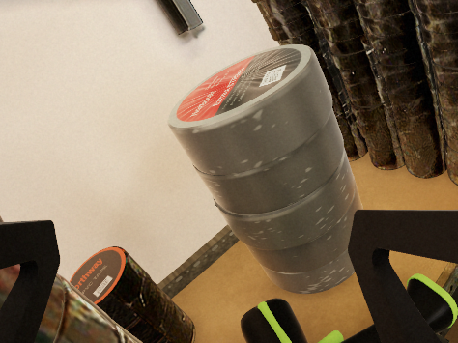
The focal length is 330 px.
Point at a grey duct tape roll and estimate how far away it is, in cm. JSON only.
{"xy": [242, 103], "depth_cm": 23.8}
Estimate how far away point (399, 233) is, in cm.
6.6
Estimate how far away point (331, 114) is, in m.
0.273
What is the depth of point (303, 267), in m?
0.328
